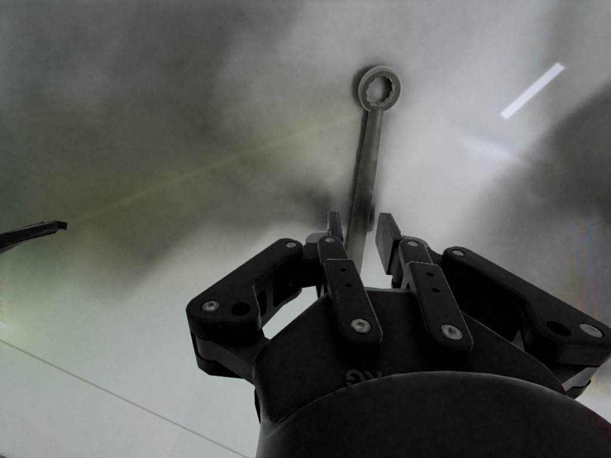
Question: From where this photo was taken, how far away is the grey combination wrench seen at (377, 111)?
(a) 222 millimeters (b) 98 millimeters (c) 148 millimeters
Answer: (c) 148 millimeters

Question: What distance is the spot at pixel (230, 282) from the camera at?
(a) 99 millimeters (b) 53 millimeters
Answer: (a) 99 millimeters

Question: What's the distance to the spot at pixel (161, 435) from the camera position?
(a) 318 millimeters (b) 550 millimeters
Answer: (a) 318 millimeters

